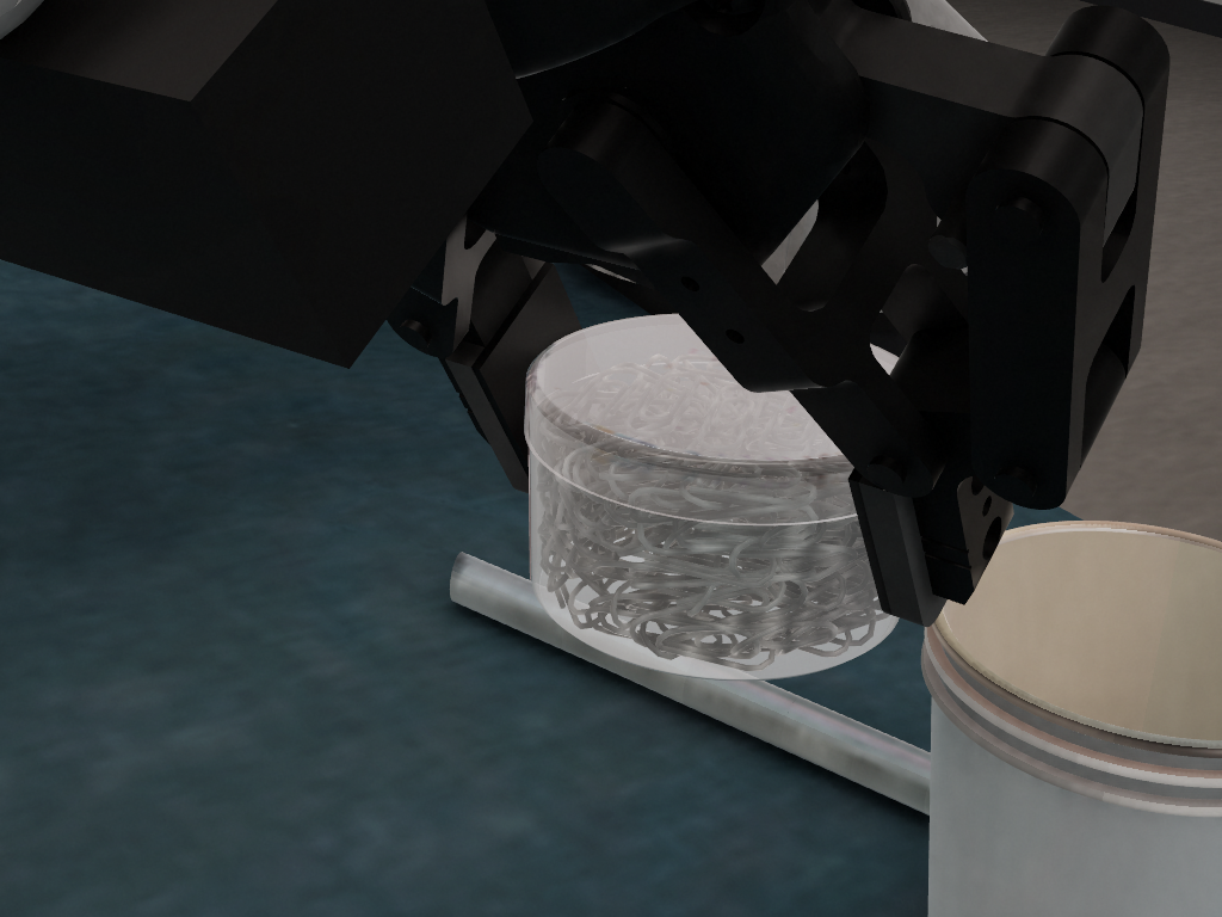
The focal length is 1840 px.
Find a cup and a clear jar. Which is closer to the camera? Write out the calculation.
Cup: pixel (998, 721), depth ≈ 29.3 cm
Clear jar: pixel (596, 573), depth ≈ 26.5 cm
Depths: 26.5 < 29.3
Closer: clear jar
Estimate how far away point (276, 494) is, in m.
0.545
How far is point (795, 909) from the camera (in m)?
0.386
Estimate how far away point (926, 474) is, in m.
0.230
